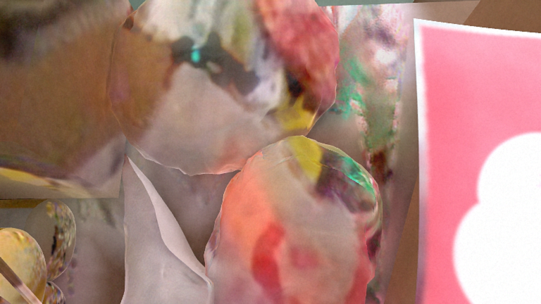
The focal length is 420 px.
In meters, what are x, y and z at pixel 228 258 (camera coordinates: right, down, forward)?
(-0.038, 0.098, 0.381)

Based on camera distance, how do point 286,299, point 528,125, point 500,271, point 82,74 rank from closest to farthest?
point 500,271
point 528,125
point 286,299
point 82,74

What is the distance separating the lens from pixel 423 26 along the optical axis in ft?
0.821

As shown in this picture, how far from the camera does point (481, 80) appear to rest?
0.762ft

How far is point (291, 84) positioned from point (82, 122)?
21.7cm

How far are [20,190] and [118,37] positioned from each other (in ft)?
0.659

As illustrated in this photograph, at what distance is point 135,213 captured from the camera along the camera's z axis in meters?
0.388

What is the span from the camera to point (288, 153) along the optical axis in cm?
40.1

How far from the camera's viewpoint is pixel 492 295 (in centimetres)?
19.9

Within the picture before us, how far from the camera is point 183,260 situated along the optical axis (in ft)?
1.158

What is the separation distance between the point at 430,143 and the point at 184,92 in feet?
0.862

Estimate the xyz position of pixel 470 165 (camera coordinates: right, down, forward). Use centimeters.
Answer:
(10.6, 0.7, 21.9)

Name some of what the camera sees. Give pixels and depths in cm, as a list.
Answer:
- pale wrapping (163,270): 33.6 cm

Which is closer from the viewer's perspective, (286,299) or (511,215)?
(511,215)

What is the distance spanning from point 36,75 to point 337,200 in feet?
0.899

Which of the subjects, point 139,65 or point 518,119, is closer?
point 518,119

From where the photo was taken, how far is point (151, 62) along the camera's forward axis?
432mm

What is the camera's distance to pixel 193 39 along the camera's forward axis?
1.449 ft
